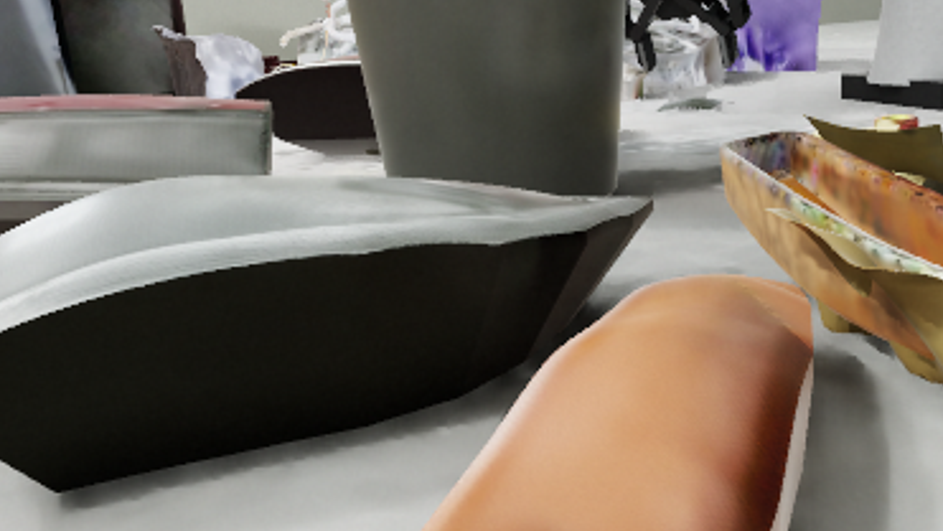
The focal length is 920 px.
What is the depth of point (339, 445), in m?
0.27
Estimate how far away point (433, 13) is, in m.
0.52
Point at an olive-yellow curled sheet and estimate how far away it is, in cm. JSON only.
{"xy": [929, 295], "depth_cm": 24.8}
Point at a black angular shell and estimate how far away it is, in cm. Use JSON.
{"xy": [179, 346], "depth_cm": 24.7}
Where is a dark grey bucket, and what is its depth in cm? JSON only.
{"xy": [514, 44], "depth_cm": 52.0}
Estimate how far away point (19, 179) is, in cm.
44.9
